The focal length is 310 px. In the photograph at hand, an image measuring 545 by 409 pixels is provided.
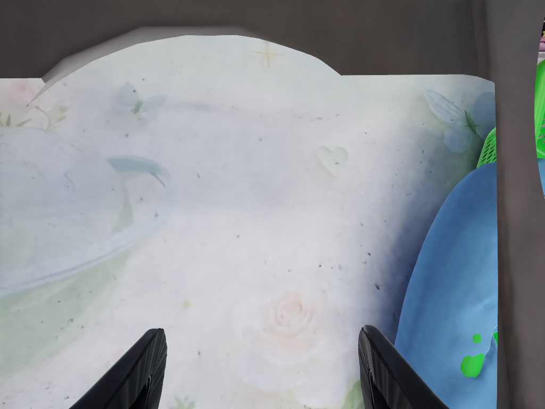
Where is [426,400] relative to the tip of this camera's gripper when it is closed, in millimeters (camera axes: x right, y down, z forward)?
(39, -2, -36)

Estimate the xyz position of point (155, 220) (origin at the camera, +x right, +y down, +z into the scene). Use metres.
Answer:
(-0.100, 0.014, 0.266)

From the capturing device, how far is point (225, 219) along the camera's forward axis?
0.912 feet

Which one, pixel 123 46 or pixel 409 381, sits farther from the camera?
pixel 409 381

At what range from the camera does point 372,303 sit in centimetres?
28.4

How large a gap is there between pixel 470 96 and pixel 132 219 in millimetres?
409

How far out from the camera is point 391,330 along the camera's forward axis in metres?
0.281

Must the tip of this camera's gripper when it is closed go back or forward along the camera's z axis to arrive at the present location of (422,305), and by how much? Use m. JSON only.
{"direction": "forward", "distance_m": 0.107}

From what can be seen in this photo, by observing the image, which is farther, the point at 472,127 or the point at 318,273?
the point at 472,127

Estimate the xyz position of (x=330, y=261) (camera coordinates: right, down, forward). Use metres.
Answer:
(0.054, 0.053, 0.287)

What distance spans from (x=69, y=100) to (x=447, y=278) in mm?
341

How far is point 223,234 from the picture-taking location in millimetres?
274

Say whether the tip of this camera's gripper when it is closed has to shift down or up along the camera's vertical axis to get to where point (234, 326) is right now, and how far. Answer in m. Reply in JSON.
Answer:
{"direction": "down", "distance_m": 0.053}

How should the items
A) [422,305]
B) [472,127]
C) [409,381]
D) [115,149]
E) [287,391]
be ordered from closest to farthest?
1. [409,381]
2. [422,305]
3. [287,391]
4. [115,149]
5. [472,127]

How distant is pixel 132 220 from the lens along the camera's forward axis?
10.31 inches

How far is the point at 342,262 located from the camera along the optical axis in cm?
28.9

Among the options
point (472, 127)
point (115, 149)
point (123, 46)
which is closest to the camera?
point (123, 46)

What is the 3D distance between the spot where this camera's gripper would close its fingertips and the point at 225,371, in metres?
0.165

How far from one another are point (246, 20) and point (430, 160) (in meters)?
0.372

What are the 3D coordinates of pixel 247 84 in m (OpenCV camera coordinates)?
(-0.026, -0.124, 0.321)

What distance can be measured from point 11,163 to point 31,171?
16mm

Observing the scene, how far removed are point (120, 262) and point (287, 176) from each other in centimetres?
16.5

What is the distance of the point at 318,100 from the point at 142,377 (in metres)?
0.306

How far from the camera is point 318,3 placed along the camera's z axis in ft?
0.053

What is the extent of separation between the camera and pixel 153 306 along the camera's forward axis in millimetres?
247

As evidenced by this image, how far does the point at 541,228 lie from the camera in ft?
0.046

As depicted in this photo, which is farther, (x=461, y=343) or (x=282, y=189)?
(x=282, y=189)
